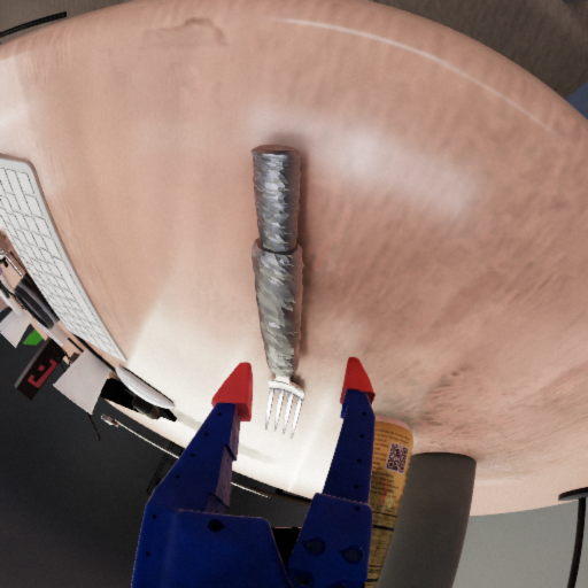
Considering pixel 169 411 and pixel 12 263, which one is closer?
pixel 12 263

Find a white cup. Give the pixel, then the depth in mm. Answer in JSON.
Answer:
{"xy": [90, 377], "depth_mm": 377}

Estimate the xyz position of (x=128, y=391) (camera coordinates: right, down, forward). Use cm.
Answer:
(-30.7, 17.9, 46.9)

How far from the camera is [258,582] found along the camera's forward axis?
0.153ft

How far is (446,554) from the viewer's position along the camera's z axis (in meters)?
0.152

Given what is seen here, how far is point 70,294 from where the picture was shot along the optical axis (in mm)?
227

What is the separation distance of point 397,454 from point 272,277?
0.151 meters

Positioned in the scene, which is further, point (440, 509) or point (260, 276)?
point (440, 509)

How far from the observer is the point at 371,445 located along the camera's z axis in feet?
0.305

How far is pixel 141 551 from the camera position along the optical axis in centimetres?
5.4

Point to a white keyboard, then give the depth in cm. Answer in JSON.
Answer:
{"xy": [54, 258], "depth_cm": 18.6}

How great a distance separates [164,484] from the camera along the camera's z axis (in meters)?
0.077

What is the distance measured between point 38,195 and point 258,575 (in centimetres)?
22.3

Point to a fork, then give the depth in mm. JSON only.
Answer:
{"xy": [271, 289], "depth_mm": 107}

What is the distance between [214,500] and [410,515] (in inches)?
8.22

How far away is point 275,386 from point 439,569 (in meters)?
0.211

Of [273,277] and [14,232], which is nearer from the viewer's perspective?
[273,277]

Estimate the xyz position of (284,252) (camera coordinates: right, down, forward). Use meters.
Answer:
(-0.003, -0.014, 0.097)

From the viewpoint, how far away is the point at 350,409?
106mm

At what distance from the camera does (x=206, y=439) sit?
95mm

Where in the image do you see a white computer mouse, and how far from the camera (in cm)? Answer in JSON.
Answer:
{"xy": [139, 389], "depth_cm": 36.9}
